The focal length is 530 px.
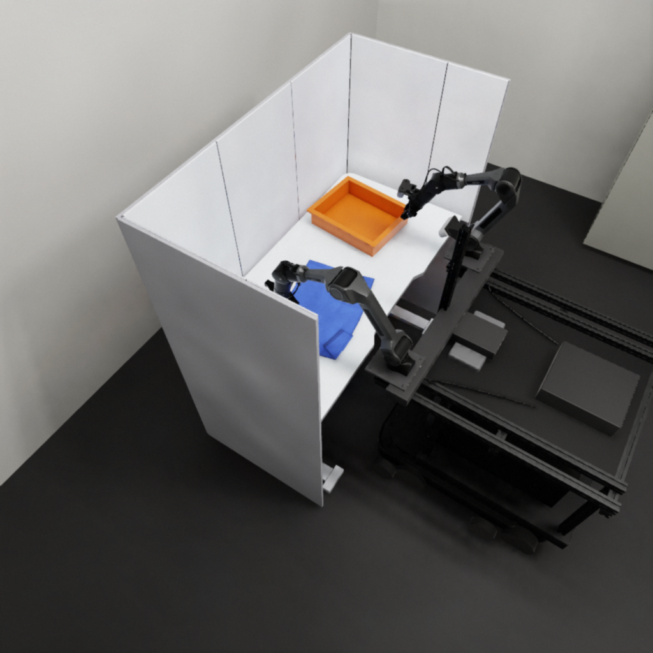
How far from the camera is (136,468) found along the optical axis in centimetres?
241.5

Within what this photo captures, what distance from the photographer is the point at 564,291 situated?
3022mm

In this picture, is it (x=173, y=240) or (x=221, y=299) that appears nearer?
(x=221, y=299)

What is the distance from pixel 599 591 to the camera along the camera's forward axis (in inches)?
83.00

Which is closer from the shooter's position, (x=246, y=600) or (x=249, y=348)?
(x=249, y=348)

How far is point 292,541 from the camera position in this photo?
7.298ft

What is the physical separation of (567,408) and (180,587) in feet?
5.29

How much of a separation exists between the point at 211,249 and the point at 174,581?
133.5 centimetres

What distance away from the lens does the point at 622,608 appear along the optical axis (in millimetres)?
2072

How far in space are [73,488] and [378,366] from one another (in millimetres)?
1534

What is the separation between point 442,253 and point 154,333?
61.19 inches

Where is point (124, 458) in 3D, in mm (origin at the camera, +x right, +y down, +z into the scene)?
(-923, 602, 2444)

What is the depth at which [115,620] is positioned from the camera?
2056 millimetres

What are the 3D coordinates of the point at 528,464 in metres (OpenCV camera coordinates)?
(0.628, 0.428, 1.659)

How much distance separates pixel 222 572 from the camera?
7.067 feet

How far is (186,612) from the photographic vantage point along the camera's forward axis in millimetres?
2070

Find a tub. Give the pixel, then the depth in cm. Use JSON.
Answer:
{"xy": [368, 218], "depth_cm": 232.5}

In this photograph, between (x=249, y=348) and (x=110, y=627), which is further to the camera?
(x=110, y=627)
